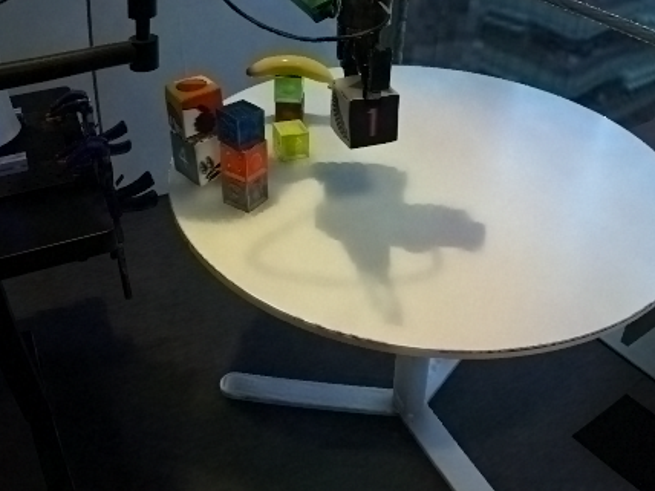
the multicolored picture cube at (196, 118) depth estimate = 1.00 meters
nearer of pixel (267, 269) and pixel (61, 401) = pixel (267, 269)
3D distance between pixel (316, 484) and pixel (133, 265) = 0.99 meters
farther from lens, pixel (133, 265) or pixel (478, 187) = pixel (133, 265)
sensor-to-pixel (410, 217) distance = 1.00 meters
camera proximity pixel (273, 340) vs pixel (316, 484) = pixel (316, 484)
